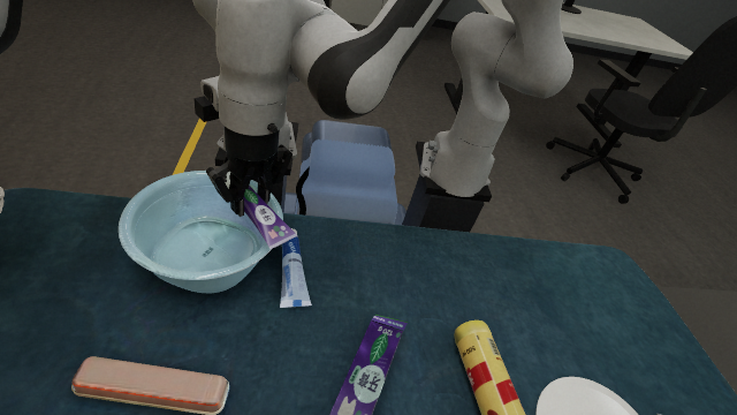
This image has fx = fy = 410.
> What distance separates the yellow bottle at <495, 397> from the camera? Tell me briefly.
61.0 cm or so.
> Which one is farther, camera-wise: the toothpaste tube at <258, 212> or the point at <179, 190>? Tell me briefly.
The farther one is the point at <179, 190>.
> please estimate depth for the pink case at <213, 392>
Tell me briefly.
That's 56.7 cm.
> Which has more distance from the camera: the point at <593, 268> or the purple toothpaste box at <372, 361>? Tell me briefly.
The point at <593, 268> is the farther one.
